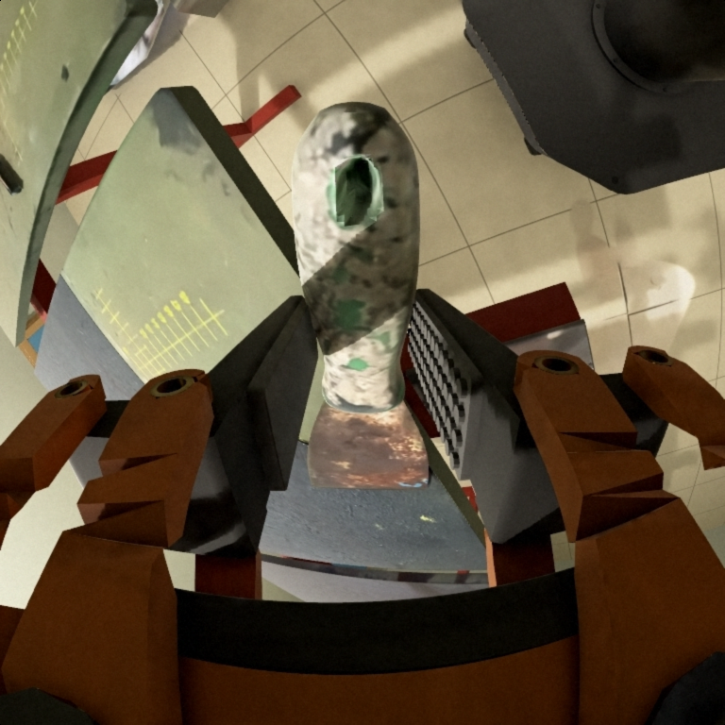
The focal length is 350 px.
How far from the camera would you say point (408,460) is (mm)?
175 mm
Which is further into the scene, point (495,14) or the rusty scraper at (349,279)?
point (495,14)
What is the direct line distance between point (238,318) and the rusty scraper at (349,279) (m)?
0.098 m
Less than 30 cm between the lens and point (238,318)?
yes
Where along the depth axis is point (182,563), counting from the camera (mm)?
1406 mm
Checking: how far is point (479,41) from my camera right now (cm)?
41.7 cm
